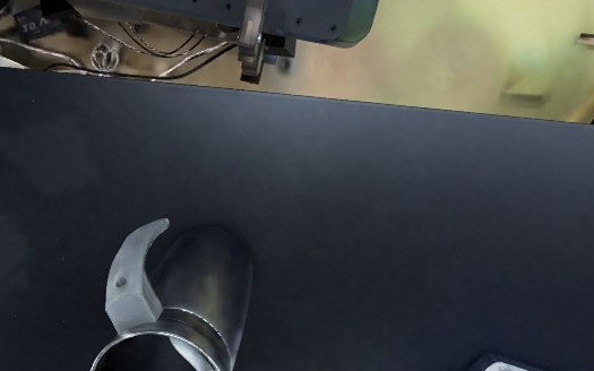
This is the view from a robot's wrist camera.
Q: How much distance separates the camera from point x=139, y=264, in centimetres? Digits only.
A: 24.1
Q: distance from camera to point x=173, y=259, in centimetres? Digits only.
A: 33.4
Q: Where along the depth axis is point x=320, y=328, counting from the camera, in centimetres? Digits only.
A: 46.5
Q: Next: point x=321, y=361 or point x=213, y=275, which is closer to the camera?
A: point x=213, y=275
